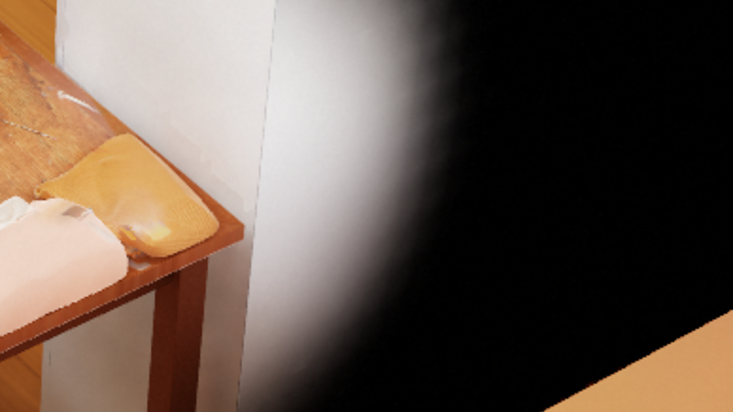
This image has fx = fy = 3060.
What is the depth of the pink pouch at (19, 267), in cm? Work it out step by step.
Physical size ≈ 10.3 cm
Opposite edges: (1, 228), (41, 315)
Apparent size = √((41 − 1)² + (315 − 228)²) = 96 px
Depth = focal length × physical size / apparent size = 3060 × 10.3 / 96 = 328.3 cm
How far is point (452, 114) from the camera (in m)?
3.56
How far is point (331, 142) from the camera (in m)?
3.44
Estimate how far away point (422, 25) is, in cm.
342.3
